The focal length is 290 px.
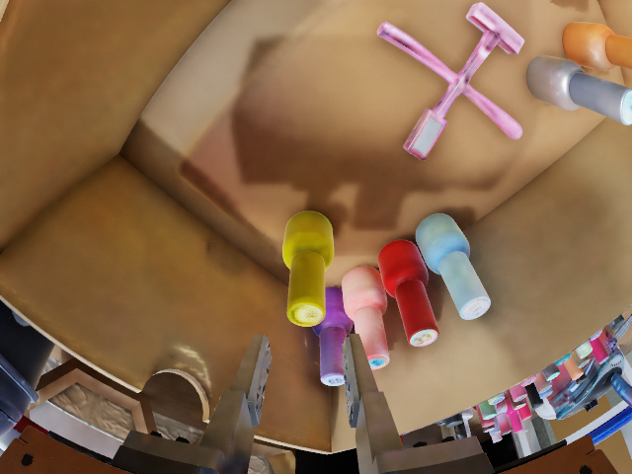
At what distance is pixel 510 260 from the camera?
6.00 inches

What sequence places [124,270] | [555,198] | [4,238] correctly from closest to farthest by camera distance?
[4,238], [124,270], [555,198]

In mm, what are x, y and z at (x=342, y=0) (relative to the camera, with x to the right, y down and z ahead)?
(13, -122, 117)

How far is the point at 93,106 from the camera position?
0.283 feet

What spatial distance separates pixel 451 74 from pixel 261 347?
0.541 ft

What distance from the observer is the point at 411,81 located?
0.464 feet

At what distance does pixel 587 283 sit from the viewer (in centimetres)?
10.4

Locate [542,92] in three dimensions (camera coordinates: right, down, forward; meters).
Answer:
(0.133, -0.085, 0.121)

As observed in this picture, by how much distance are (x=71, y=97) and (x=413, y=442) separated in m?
0.775

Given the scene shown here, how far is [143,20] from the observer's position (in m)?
0.070

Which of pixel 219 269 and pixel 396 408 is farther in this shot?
pixel 219 269

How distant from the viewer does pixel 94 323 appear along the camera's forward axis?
0.322 ft

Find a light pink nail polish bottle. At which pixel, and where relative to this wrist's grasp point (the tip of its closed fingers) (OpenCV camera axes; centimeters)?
[361, 287], offset (3.5, -1.5, 7.3)

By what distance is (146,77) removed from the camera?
113 millimetres

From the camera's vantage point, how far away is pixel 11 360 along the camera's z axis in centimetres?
7.9

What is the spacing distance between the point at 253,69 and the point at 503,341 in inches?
7.73

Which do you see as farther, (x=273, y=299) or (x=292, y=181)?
(x=273, y=299)

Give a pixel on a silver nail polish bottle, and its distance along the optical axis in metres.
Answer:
(544, 88), 0.117 metres

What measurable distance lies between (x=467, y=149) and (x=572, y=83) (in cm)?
8.1

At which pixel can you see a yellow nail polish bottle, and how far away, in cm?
(312, 236), 16.6 cm
